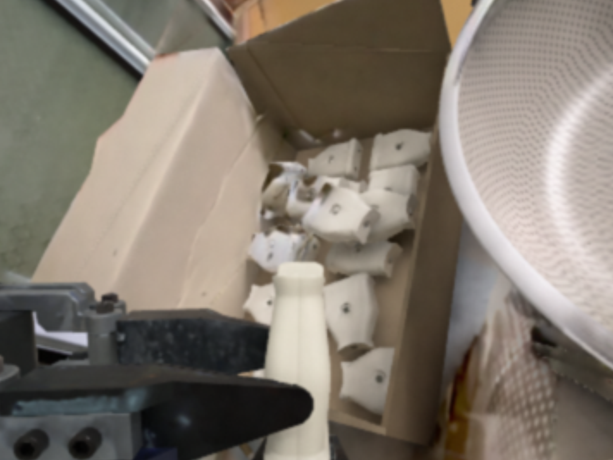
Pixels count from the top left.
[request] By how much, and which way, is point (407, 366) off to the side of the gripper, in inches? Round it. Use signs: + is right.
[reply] 2
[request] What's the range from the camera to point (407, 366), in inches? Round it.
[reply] 7
